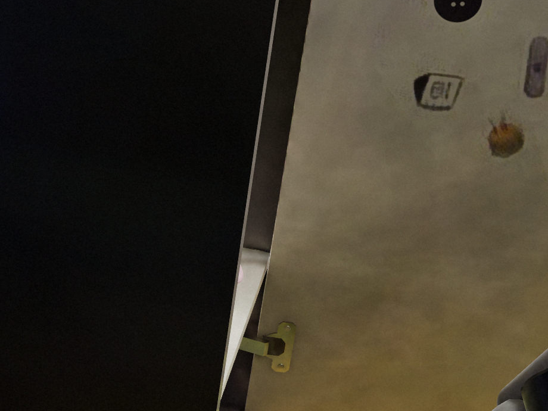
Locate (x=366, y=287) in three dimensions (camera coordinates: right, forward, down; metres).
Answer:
(0.091, 1.369, 0.081)

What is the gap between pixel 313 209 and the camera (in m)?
1.325

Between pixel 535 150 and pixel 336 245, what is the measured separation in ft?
0.695

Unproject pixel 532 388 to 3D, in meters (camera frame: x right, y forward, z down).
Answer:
(0.181, 0.967, 0.128)

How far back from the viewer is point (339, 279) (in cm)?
136.5

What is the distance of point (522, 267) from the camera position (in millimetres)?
1352

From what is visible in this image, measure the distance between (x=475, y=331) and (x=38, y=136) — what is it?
0.620 meters

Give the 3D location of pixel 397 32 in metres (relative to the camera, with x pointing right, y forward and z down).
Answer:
(0.109, 1.232, -0.153)

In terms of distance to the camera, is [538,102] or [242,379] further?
[242,379]

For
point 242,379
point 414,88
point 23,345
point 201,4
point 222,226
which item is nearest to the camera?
point 201,4

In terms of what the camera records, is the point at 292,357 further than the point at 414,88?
Yes

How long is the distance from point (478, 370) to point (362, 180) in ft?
0.833

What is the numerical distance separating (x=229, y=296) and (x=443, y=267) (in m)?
0.451

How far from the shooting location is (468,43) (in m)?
1.235

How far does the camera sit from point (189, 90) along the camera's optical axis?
878 mm

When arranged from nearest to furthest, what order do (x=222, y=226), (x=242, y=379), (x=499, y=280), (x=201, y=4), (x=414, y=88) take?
(x=201, y=4)
(x=222, y=226)
(x=414, y=88)
(x=499, y=280)
(x=242, y=379)

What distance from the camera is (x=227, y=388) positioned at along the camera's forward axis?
4.832 feet

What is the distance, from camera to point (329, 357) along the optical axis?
1413 mm

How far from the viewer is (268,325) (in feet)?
4.577

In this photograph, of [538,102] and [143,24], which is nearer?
[143,24]

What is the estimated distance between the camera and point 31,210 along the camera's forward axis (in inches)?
37.11

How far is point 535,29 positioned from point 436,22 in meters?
0.088

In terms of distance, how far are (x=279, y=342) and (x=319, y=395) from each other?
8.0 centimetres
